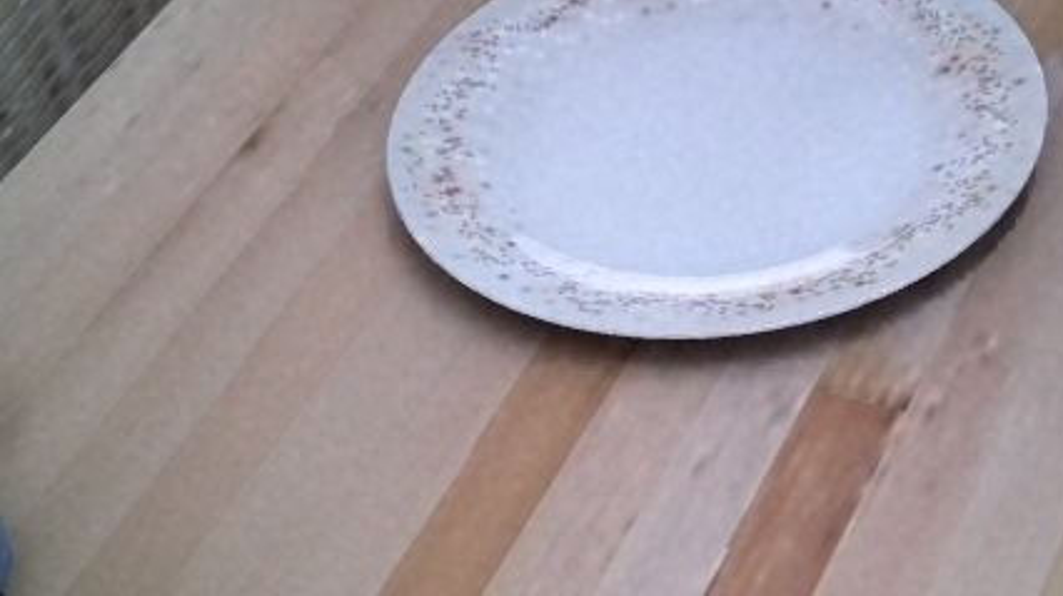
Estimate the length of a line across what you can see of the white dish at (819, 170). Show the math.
Actual size ~ 25.4 cm
Opposite edges: (389, 133), (1045, 133)
Apparent size = 1045 - 389 = 656 px
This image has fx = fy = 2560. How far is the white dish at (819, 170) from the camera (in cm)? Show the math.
Depth = focal length * actual size / apparent size = 2560 * 25.4 / 656 = 99.1 cm
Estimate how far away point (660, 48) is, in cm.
105.0
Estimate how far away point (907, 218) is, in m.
0.940
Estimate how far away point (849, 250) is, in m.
0.932
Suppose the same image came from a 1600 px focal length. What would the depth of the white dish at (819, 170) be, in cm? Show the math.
Depth = focal length * actual size / apparent size = 1600 * 25.4 / 656 = 62.0 cm
